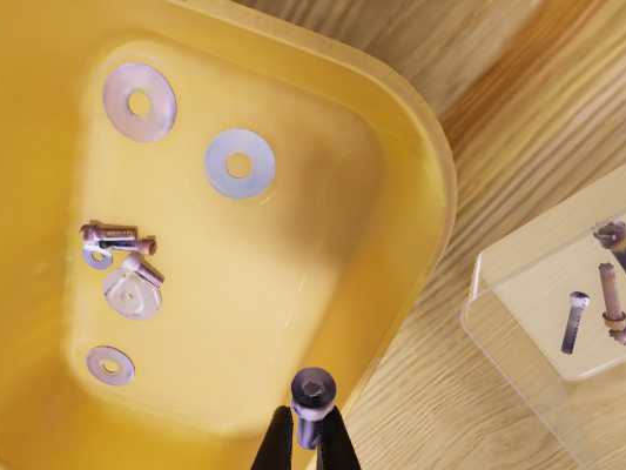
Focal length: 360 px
Q1. Using depth, how far is the bolt @ (130, 266) from the blue washer @ (255, 187)? No need to be exact. Say it as you would aloud.
A1. eight centimetres

Q2. Find the distance between the point at (45, 370) and the camera. No need to be exact. Say it as you would aloud.
A2. twenty centimetres

Q3. What depth does the camera see the bolt @ (130, 266) at? No need to be exact. Say it as you would aloud.
A3. eighteen centimetres

Q4. How far into the scene is the blue washer @ (255, 187), counting from the camera? No need to be exact. Say it as you would aloud.
A4. seventeen centimetres

